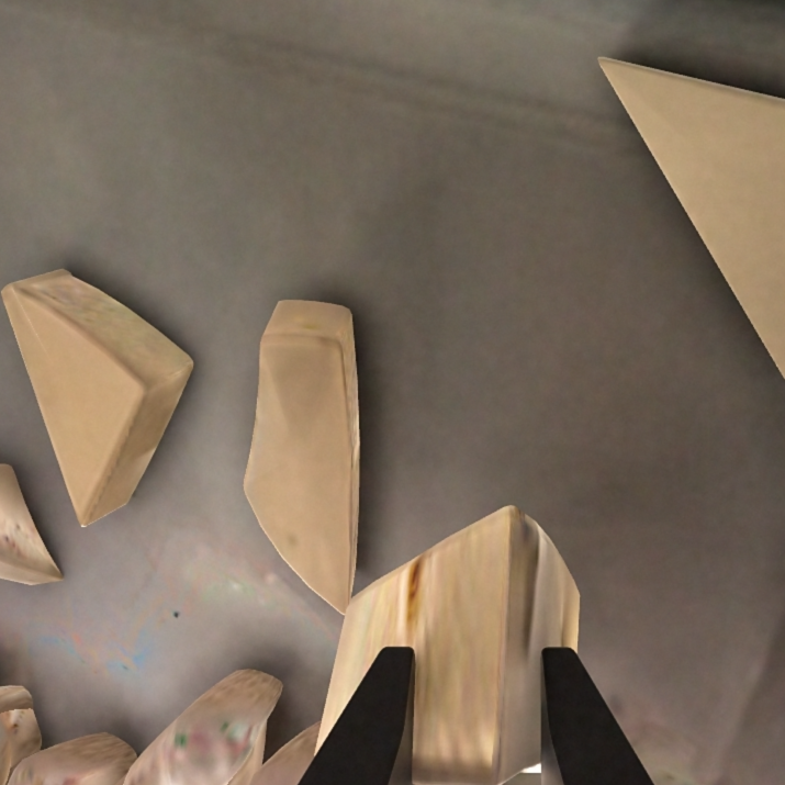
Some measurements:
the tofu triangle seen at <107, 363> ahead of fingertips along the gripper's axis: 9 cm.
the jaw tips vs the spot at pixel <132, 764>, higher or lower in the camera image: Higher.
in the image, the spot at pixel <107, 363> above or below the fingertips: Above.
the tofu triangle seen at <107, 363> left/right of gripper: Left.
